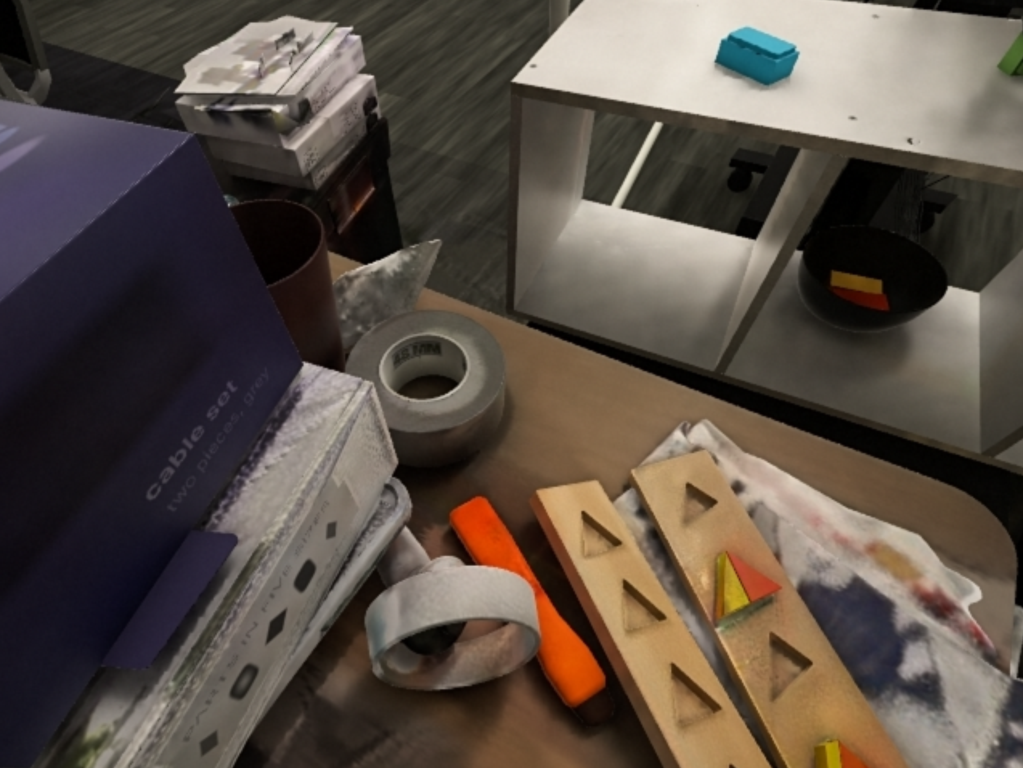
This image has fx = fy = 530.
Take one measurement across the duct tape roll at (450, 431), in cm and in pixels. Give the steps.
Physical size ≈ 11.9 cm
Edges: (395, 316), (477, 449)
Apparent size = sqrt((477 - 395)^2 + (449 - 316)^2) = 156 px
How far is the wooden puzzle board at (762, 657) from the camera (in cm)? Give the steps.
Physical size ≈ 5.8 cm
Edges: (731, 678), (817, 623)
Apparent size = sqrt((817 - 731)^2 + (678 - 623)^2) = 102 px
Distance = focal length * physical size / apparent size = 530 * 5.8 / 102 = 30.1 cm
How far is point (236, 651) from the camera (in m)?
0.201
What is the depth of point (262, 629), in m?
0.214
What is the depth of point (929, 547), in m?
0.326
